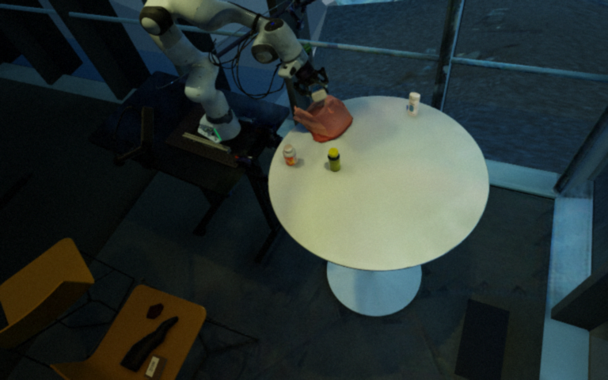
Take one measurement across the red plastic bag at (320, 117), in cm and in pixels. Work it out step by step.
Actual size ≈ 19.9 cm
Endpoints: (308, 130), (339, 99)
Size in pixels = sqrt((339 - 308)^2 + (130 - 99)^2) = 44 px
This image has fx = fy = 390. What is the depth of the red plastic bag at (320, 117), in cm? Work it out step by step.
Depth = focal length * actual size / size in pixels = 390 * 19.9 / 44 = 176.4 cm
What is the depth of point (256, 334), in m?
2.380
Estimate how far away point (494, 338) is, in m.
2.178
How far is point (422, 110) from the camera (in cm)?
181.0
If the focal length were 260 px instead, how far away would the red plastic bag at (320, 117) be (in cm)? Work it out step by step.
Depth = focal length * actual size / size in pixels = 260 * 19.9 / 44 = 117.6 cm
